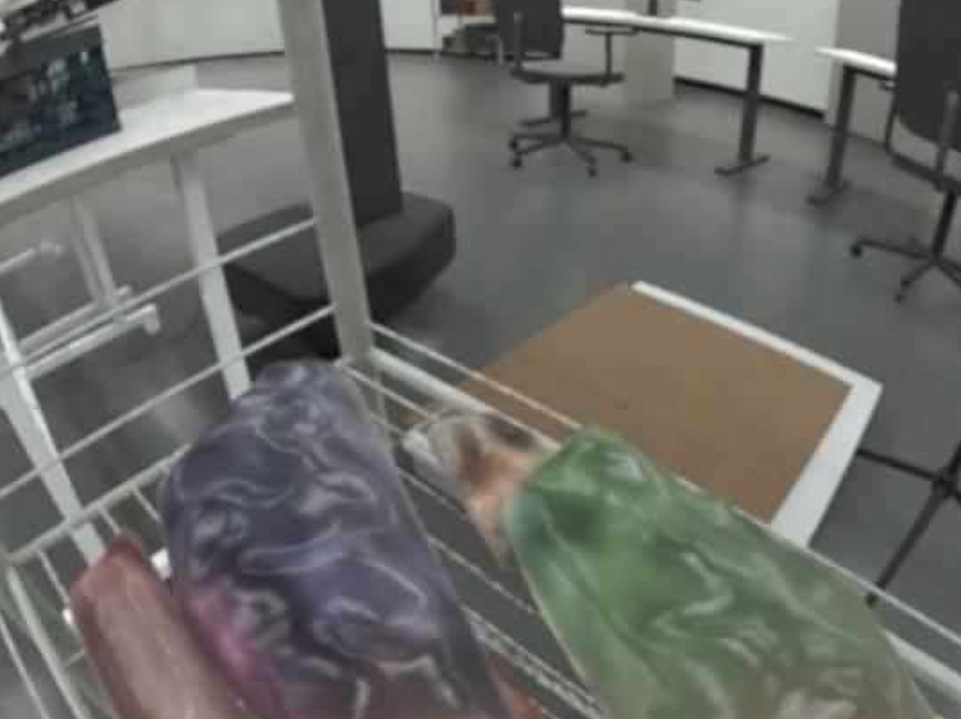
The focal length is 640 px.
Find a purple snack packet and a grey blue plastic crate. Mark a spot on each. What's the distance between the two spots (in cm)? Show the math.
Purple snack packet: at (387, 664), depth ≈ 17.6 cm
Grey blue plastic crate: at (86, 92), depth ≈ 64.8 cm
Gap across the image ≈ 67.5 cm
Depth gap = 64.8 - 17.6 = 47.2 cm
Total distance = √(gap across the image² + depth gap²) = √(67.5² + 47.2²) = 82.4 cm
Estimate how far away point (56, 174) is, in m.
0.573
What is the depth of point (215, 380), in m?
1.590
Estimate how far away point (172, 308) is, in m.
1.940
